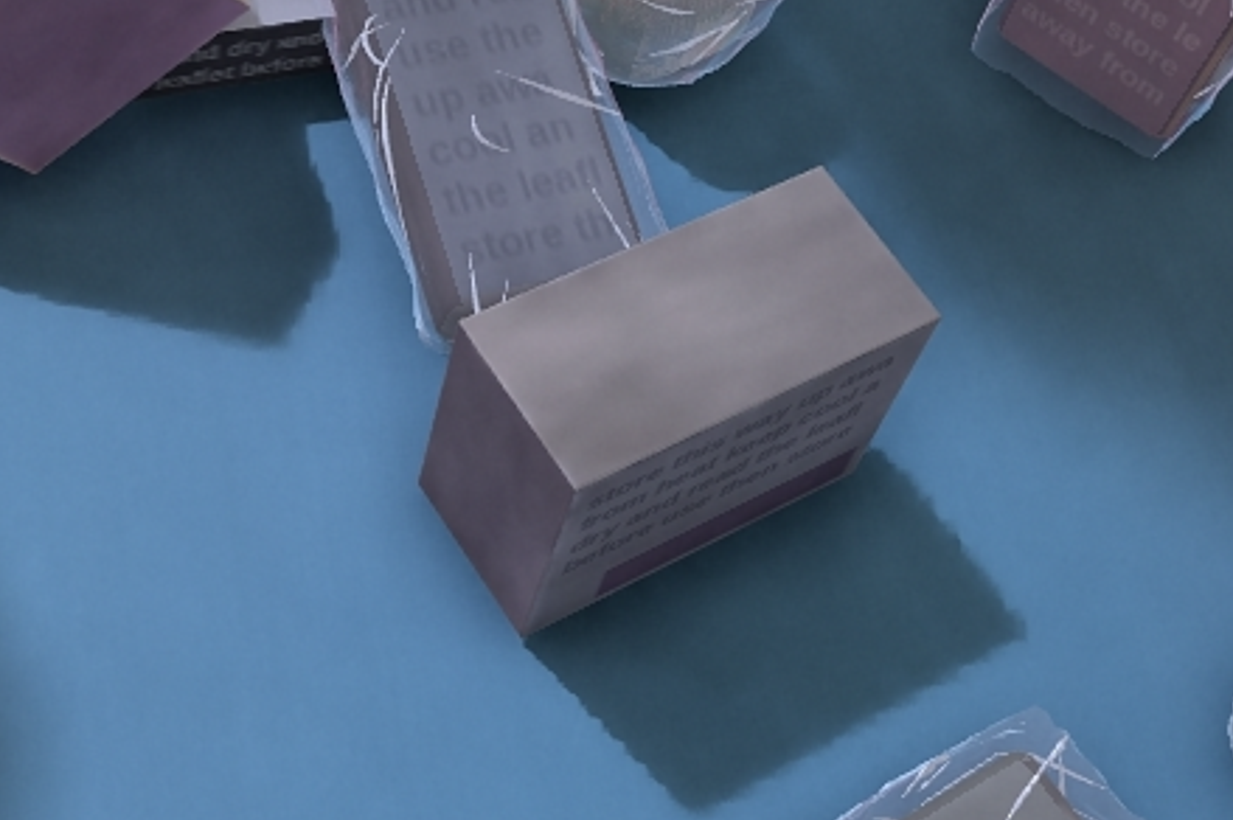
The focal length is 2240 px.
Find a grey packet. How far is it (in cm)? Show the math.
Pixel: (419, 15)
Edges: (340, 90), (578, 7)
Apparent span = √((578 − 340)² + (90 − 7)²) = 252 px
True span ≈ 3.6 cm
Depth = focal length × true span ÷ apparent span = 2240 × 3.6 ÷ 252 = 32.0 cm
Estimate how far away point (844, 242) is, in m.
0.29
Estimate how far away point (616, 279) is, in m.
0.28
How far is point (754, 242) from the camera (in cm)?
28.7
